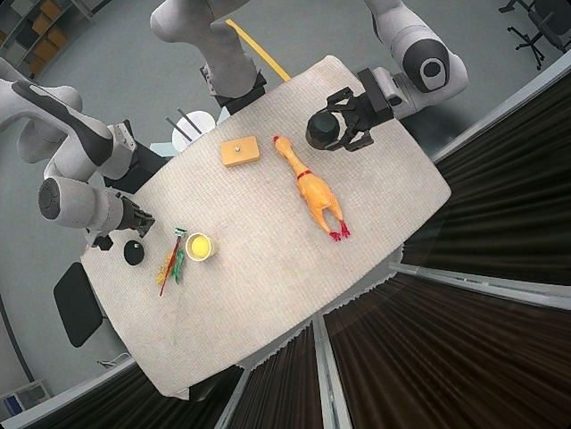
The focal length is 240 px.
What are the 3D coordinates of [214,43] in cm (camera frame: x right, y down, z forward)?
(-17.1, -41.1, 46.9)

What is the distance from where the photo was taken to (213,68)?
57.7cm

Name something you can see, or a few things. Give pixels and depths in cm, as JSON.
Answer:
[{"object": "dice dish", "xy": [130, 253], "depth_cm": 68.1}, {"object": "feather shuttlecock", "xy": [164, 273], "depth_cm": 66.1}, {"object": "dark faceted container", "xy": [318, 131], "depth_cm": 47.5}, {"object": "tan rectangular block", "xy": [230, 158], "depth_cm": 66.2}, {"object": "orange rubber chicken", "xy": [323, 197], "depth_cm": 59.7}, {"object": "white paper cup", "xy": [189, 246], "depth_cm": 61.0}]

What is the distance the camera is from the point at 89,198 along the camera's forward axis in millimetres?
334

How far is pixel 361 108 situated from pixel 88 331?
157.6 centimetres

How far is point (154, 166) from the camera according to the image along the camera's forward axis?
33.71 inches

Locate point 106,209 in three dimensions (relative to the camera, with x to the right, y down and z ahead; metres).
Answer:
(-0.344, -0.009, 0.382)

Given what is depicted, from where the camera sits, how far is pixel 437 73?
0.29m

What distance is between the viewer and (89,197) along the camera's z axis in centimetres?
33.5

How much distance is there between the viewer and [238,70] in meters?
0.61

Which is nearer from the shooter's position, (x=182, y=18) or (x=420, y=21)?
(x=420, y=21)

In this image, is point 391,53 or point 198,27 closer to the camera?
point 391,53

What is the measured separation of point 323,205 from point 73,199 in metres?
0.54

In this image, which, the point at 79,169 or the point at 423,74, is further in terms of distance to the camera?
the point at 79,169

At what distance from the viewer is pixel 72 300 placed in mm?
947

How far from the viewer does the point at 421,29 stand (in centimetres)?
26.6

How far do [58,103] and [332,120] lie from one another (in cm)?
53.7

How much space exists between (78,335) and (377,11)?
183.4cm
